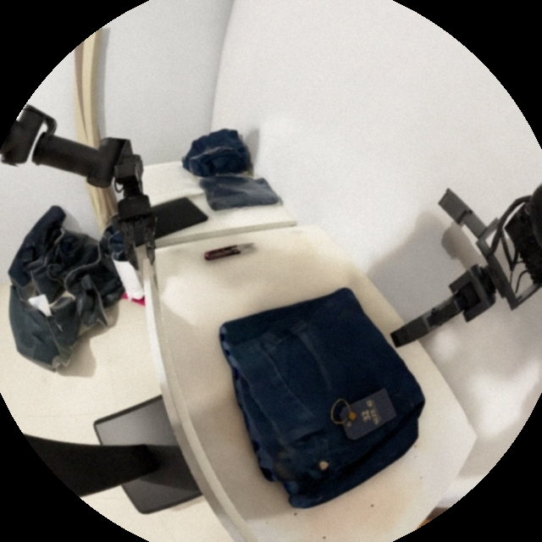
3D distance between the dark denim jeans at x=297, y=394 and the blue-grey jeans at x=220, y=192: 25.3in.
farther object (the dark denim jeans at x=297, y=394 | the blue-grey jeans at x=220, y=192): The blue-grey jeans.
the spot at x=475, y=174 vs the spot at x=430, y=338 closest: The spot at x=475, y=174.
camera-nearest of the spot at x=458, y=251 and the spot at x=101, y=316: The spot at x=458, y=251.
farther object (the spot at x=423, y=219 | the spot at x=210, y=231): The spot at x=210, y=231.
